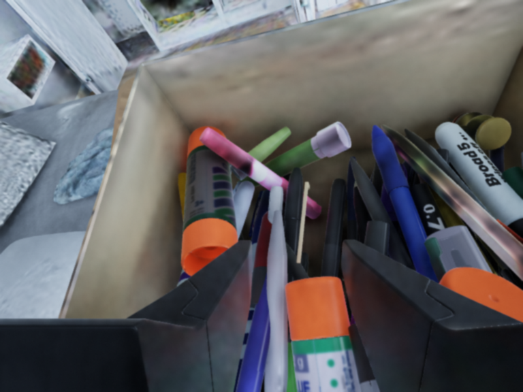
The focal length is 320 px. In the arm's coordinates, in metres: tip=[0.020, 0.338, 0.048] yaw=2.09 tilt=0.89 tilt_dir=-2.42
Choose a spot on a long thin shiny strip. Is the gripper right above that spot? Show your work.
Long thin shiny strip: at (480, 220)
Where the gripper would land: (310, 279)
Offset right in the picture ≈ 0.068 m
Offset up in the picture ≈ 0.019 m
Picture right, in the arm's axes = (cos(yaw), sin(yaw)) = (cos(2.09), sin(2.09)) = (-0.496, 0.868)
Picture up, in the arm's axes = (-sin(yaw), cos(yaw)) = (-0.868, -0.496)
Move = offset right · picture right + offset up · picture up = 0.068 · (-0.496, 0.868) + 0.019 · (-0.868, -0.496) = (-0.050, 0.050) m
Goal = tip + move = (0.020, 0.338) + (-0.050, 0.050) = (-0.030, 0.388) m
Distance to move = √((-0.050)² + 0.050²) = 0.071 m
Lined up (within 0.02 m)? 0.071 ≥ 0.02, so no
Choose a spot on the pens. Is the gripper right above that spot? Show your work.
Pens: at (321, 148)
Where the gripper would land: (310, 279)
Offset right in the picture ≈ 0.008 m
Offset up in the picture ≈ 0.079 m
Picture right, in the arm's axes = (cos(yaw), sin(yaw)) = (cos(2.09), sin(2.09)) = (-0.496, 0.868)
Picture up, in the arm's axes = (-sin(yaw), cos(yaw)) = (-0.868, -0.496)
Move = offset right · picture right + offset up · picture up = 0.008 · (-0.496, 0.868) + 0.079 · (-0.868, -0.496) = (-0.073, -0.032) m
Goal = tip + move = (0.020, 0.338) + (-0.073, -0.032) = (-0.053, 0.306) m
Distance to move = √((-0.073)² + (-0.032)²) = 0.080 m
Lined up (within 0.02 m)? 0.080 ≥ 0.02, so no
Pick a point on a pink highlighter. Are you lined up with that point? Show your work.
Pink highlighter: at (218, 143)
Where the gripper would land: (310, 279)
Offset right in the picture ≈ -0.043 m
Offset up in the picture ≈ 0.073 m
Picture right, in the arm's axes = (cos(yaw), sin(yaw)) = (cos(2.09), sin(2.09)) = (-0.496, 0.868)
Picture up, in the arm's axes = (-sin(yaw), cos(yaw)) = (-0.868, -0.496)
Move = offset right · picture right + offset up · picture up = -0.043 · (-0.496, 0.868) + 0.073 · (-0.868, -0.496) = (-0.042, -0.074) m
Goal = tip + move = (0.020, 0.338) + (-0.042, -0.074) = (-0.022, 0.264) m
Distance to move = √((-0.042)² + (-0.074)²) = 0.085 m
Lined up (within 0.02 m)? 0.085 ≥ 0.02, so no
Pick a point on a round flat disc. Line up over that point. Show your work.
Round flat disc: at (486, 138)
Where the gripper would land: (310, 279)
Offset right in the picture ≈ 0.093 m
Offset up in the picture ≈ 0.075 m
Picture right, in the arm's axes = (cos(yaw), sin(yaw)) = (cos(2.09), sin(2.09)) = (-0.496, 0.868)
Picture up, in the arm's axes = (-sin(yaw), cos(yaw)) = (-0.868, -0.496)
Move = offset right · picture right + offset up · picture up = 0.093 · (-0.496, 0.868) + 0.075 · (-0.868, -0.496) = (-0.111, 0.044) m
Goal = tip + move = (0.020, 0.338) + (-0.111, 0.044) = (-0.091, 0.382) m
Distance to move = √((-0.111)² + 0.044²) = 0.119 m
Lined up to begin with (within 0.02 m)? 0.119 ≥ 0.02, so no
